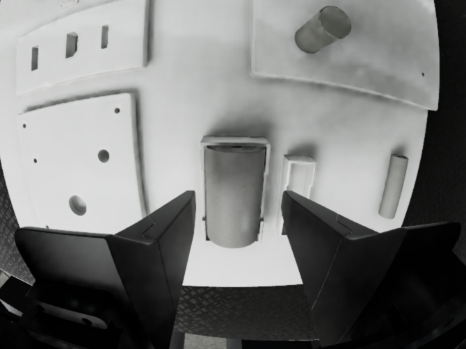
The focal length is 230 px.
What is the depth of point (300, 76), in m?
0.112
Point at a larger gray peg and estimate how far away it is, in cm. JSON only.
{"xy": [310, 40], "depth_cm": 8.8}
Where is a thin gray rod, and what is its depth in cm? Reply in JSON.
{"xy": [395, 192], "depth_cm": 13.8}
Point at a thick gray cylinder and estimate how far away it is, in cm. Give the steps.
Pixel: (227, 204)
Edges: (235, 145), (235, 248)
Size in the image = 248 − 145 = 103 px
Physical size ≈ 5.9 cm
Depth = focal length × physical size / size in the image = 230 × 5.9 / 103 = 13.2 cm
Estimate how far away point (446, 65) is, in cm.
11.2
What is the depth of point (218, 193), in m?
0.121
